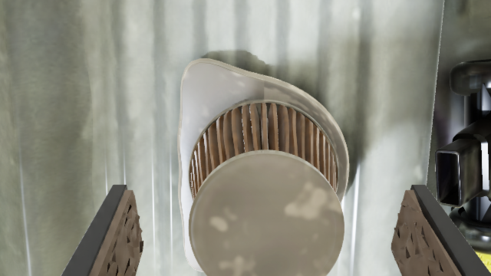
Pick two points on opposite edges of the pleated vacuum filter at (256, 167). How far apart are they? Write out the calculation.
Physical span ≈ 8.2 cm
Opposite edges: (178, 167), (349, 167)
Apparent span = 349 − 178 = 171 px
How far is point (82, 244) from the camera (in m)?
0.097
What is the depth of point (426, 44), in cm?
20.0
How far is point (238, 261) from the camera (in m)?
0.124
